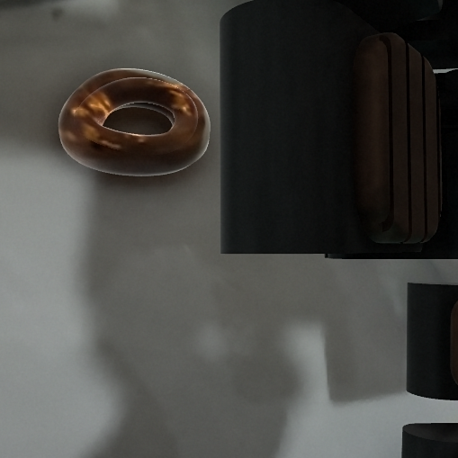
Question: Width across the copper ring seen at (x=153, y=154), please. Give it in cm.
Answer: 4.3 cm.

Question: Give the depth of the copper ring seen at (x=153, y=154) relative to the camera. Give it in cm.
Answer: 15.3 cm.

